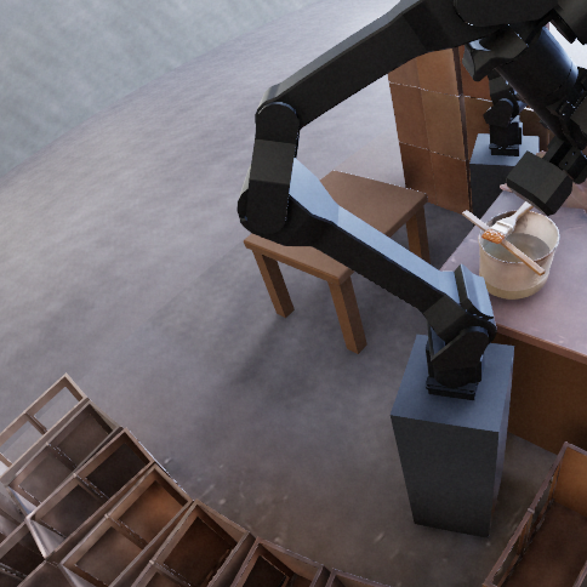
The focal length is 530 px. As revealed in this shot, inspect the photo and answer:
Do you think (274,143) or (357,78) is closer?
(357,78)

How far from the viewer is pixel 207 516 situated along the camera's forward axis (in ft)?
2.814

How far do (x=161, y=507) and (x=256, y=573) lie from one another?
0.259 meters

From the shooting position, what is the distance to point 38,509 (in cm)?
88.8

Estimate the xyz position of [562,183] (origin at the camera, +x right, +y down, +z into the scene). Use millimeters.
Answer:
(231, -98, 413)

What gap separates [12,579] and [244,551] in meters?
0.590

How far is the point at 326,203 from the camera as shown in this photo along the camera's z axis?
0.502 metres

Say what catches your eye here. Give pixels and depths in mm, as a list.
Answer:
- brown box [84, 472]: 945 mm

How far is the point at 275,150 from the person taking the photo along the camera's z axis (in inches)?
17.10

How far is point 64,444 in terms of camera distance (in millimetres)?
1073

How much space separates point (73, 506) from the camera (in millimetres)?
960

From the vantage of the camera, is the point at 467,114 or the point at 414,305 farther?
the point at 467,114

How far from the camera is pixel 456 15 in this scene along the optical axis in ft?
1.102

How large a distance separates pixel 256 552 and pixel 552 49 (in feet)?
2.488

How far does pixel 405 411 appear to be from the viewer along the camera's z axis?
649 millimetres

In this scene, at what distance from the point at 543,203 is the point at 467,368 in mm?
253

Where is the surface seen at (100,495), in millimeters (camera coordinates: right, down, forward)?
(-403, 407, 987)

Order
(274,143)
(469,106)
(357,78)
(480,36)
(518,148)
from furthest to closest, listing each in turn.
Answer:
(469,106) > (518,148) > (274,143) > (357,78) > (480,36)
